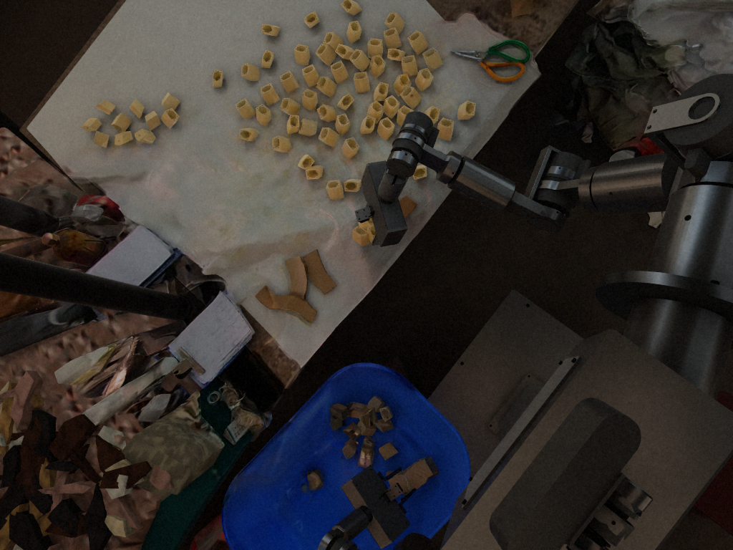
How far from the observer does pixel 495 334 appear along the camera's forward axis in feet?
5.258

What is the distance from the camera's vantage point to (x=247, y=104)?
1525 mm

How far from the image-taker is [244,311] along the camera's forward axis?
1.466m

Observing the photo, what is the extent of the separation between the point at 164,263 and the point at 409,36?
2.873ft

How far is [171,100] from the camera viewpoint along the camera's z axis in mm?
1587

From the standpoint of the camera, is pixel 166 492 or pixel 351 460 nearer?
pixel 166 492

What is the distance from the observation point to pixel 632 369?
0.636m

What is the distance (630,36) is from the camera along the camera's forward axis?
1.633 meters

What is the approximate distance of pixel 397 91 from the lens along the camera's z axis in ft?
4.792

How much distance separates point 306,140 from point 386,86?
248mm

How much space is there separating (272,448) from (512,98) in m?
1.087

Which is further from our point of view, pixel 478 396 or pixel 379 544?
pixel 478 396

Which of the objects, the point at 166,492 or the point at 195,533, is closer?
the point at 166,492

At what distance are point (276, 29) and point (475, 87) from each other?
0.574 meters

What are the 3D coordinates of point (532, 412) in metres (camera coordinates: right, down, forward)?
(0.217, 0.181, 0.749)

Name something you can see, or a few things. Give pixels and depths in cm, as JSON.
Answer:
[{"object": "white papers", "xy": [223, 314], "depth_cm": 144.8}, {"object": "dark green bag", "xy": [607, 54], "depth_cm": 163.5}]

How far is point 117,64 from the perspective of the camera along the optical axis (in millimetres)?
1687

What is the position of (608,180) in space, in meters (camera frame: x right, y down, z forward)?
(0.422, -0.164, 0.996)
